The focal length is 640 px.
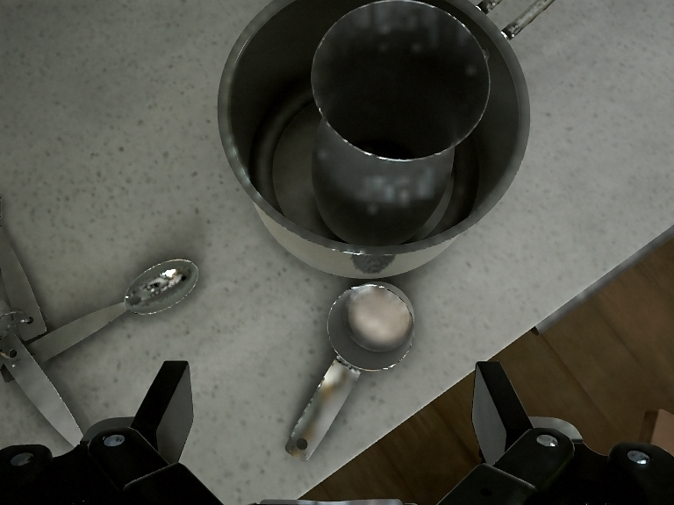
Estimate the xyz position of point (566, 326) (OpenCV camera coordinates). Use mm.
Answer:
(485, 157, 1348)

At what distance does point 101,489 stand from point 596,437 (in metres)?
1.327

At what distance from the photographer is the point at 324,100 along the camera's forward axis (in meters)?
0.310

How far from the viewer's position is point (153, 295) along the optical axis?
424 millimetres

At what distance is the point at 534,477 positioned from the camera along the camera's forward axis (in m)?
0.134

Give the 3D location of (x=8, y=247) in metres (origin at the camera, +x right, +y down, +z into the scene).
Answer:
(-0.221, -0.003, 0.428)

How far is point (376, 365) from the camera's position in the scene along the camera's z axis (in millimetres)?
394

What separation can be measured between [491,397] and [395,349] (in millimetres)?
241

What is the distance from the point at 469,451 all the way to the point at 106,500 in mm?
1230

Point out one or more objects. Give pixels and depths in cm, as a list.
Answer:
- silver measuring spoons (169, 274): 42.5 cm
- silver scoop (376, 325): 41.5 cm
- silver cup (373, 106): 40.3 cm

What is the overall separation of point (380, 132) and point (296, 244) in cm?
11.1

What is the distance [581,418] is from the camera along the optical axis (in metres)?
1.302

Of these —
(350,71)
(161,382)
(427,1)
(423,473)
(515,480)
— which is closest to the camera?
(515,480)

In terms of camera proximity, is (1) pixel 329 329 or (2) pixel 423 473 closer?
(1) pixel 329 329

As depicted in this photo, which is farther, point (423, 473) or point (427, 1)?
point (423, 473)

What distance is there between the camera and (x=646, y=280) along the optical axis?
4.516ft

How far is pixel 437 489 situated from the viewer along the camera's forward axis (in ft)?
4.141

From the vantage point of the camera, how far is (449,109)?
0.343 metres
